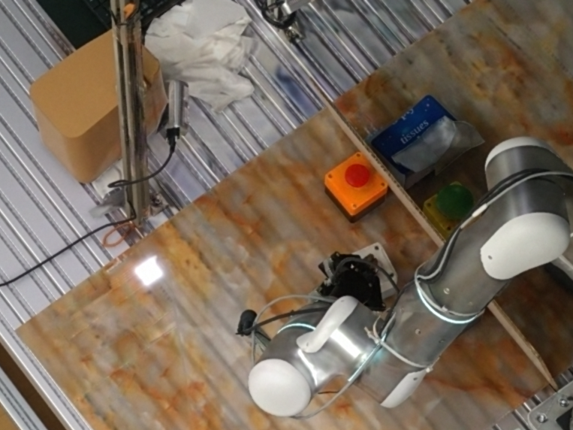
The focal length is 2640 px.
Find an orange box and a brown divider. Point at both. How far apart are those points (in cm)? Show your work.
Orange box: pixel (357, 175), depth ≈ 428.0 cm
Brown divider: pixel (422, 219), depth ≈ 410.6 cm
Gap in the image plane ≈ 11.9 cm
Depth gap = 428.0 - 410.6 = 17.4 cm
Distance = √(gap in the image plane² + depth gap²) = √(11.9² + 17.4²) = 21.1 cm
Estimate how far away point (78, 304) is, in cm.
429.5
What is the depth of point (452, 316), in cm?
366.2
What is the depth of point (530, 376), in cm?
424.3
